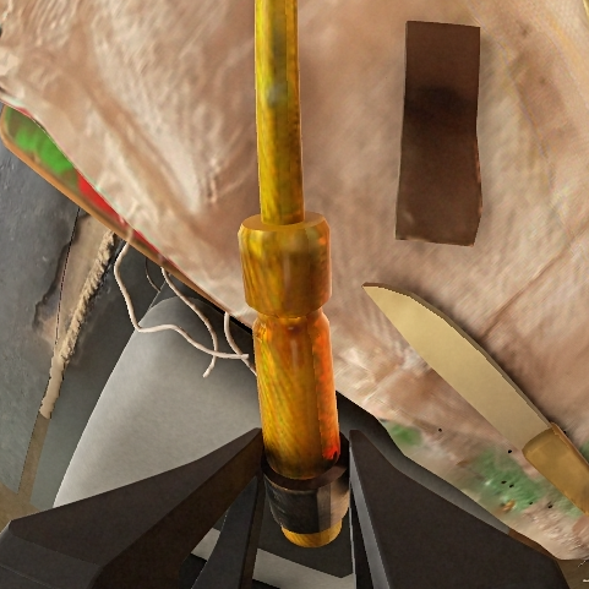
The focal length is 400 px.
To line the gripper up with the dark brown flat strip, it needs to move 0.031 m right.
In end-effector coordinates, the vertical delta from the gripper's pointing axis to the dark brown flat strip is 0.071 m up.
